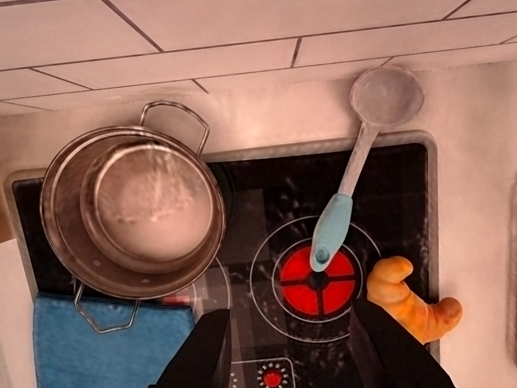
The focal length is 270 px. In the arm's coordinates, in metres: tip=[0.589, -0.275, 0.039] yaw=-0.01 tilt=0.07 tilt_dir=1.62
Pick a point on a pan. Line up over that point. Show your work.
Pan: at (157, 198)
Where the gripper would land: (283, 266)
Offset right in the picture ≈ -0.081 m
Offset up in the picture ≈ 0.047 m
Picture right, in the arm's axes = (cos(yaw), sin(yaw)) = (cos(-0.01), sin(-0.01)) = (1.000, -0.010)
Picture up, in the arm's axes = (-sin(yaw), cos(yaw)) = (0.010, 1.000)
Move = offset right × picture right + offset up × picture up = -0.081 × (1.000, -0.010) + 0.047 × (0.010, 1.000) = (-0.081, 0.048) m
Goal = tip + move = (0.589, -0.275) + (-0.081, 0.048) = (0.508, -0.227) m
Distance to move = √((-0.081)² + 0.048²) = 0.094 m
Lined up to begin with (within 0.02 m)? 0.094 ≥ 0.02, so no
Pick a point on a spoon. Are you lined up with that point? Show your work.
Spoon: at (401, 104)
Where the gripper would land: (283, 266)
Offset right in the picture ≈ 0.070 m
Offset up in the picture ≈ 0.105 m
Picture right, in the arm's axes = (cos(yaw), sin(yaw)) = (cos(-0.01), sin(-0.01)) = (1.000, -0.010)
Picture up, in the arm's axes = (-sin(yaw), cos(yaw)) = (0.010, 1.000)
Move = offset right × picture right + offset up × picture up = 0.070 × (1.000, -0.010) + 0.105 × (0.010, 1.000) = (0.071, 0.104) m
Goal = tip + move = (0.589, -0.275) + (0.071, 0.104) = (0.660, -0.171) m
Distance to move = √(0.071² + 0.104²) = 0.126 m
Lined up (within 0.02 m)? 0.126 ≥ 0.02, so no
